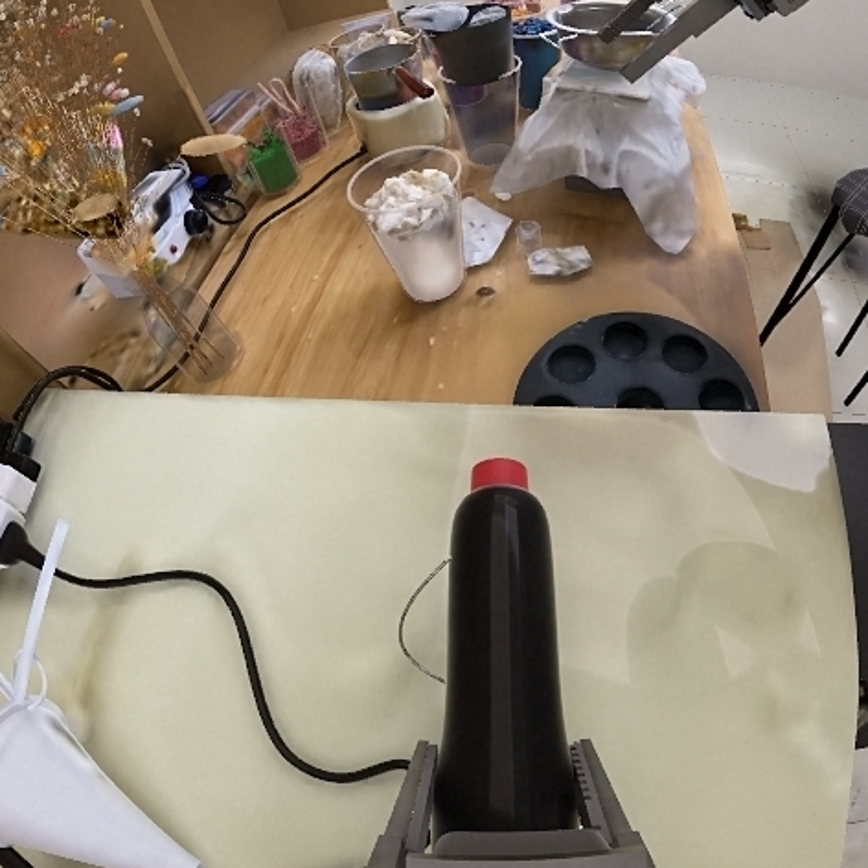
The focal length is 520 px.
Q: what correction lines the end effector up with the dried flower vase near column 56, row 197? horizontal and vertical
Answer in a sentence.
A: To face the dried flower vase head-on, the hand should translate 33.1 cm left and 28.1 cm up.
Q: Along the approach direction, how far must the gripper still advance to reach the dried flower vase? Answer in a sentence.
A: The forward offset of the dried flower vase from the gripper's fingertips along the approach axis is 9.3 cm.
